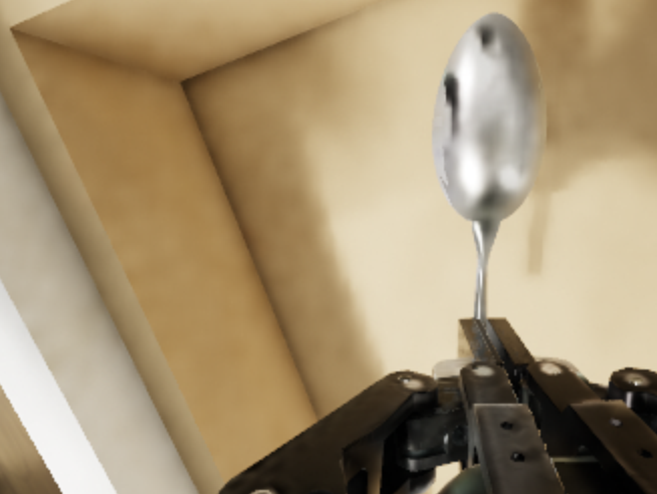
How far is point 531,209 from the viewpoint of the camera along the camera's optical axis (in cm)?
26.1

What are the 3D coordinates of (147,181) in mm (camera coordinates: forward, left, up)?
(220, 74, 26)

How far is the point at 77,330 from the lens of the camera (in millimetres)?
172

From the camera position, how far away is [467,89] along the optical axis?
0.137m

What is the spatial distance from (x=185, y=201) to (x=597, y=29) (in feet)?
0.744

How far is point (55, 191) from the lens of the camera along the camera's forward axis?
0.183 metres

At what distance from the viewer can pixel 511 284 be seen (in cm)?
27.0

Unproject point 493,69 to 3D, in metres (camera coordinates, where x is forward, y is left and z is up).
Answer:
(0.135, -0.049, 0.049)

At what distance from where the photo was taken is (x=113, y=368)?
18.0 centimetres

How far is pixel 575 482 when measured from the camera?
7.8 centimetres

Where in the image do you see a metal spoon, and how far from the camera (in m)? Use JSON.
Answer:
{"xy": [467, 121], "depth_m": 0.137}

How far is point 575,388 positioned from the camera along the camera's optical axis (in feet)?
0.343
